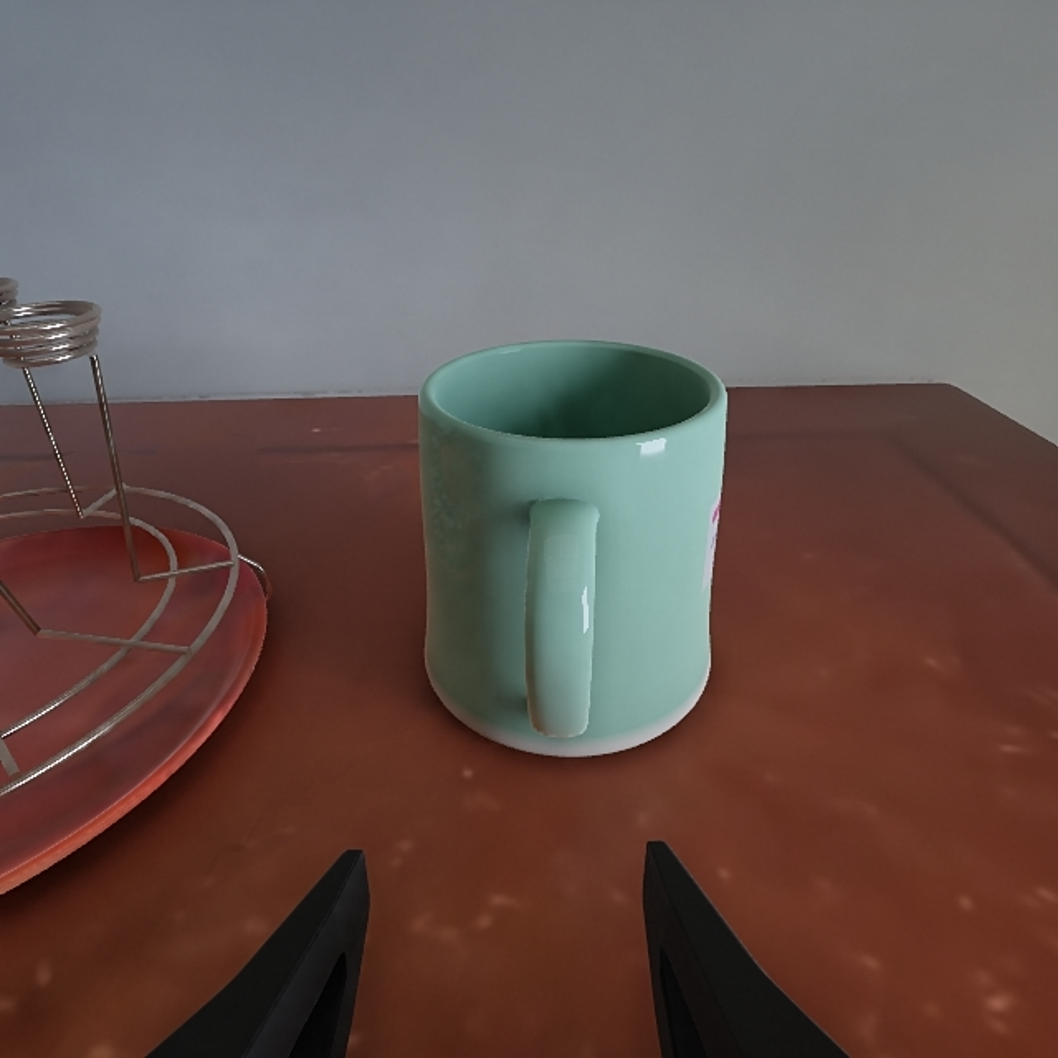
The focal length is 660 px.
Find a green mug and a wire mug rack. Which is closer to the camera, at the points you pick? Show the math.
Green mug: at (620, 500), depth: about 15.5 cm
Wire mug rack: at (113, 691), depth: about 21.7 cm
Comparison: 15.5 < 21.7
Answer: green mug
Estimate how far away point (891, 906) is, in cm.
15.7
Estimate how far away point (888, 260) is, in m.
0.420
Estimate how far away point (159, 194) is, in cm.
39.3
